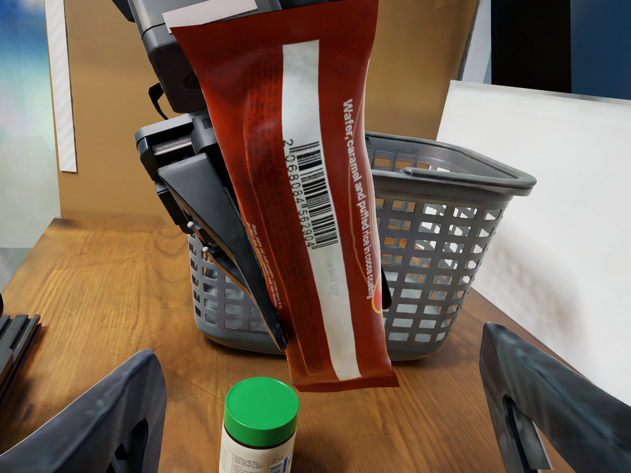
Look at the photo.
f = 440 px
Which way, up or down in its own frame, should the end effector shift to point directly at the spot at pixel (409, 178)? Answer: down
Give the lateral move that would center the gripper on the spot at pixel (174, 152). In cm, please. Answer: left 5.9cm
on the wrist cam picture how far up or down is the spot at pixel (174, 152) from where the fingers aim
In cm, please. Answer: up 1.1cm
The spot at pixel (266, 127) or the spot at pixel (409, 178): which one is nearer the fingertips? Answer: the spot at pixel (266, 127)
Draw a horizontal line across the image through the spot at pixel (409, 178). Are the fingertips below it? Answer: yes
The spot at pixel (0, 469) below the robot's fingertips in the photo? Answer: yes
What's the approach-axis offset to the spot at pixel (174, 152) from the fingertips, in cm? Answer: about 11.1cm
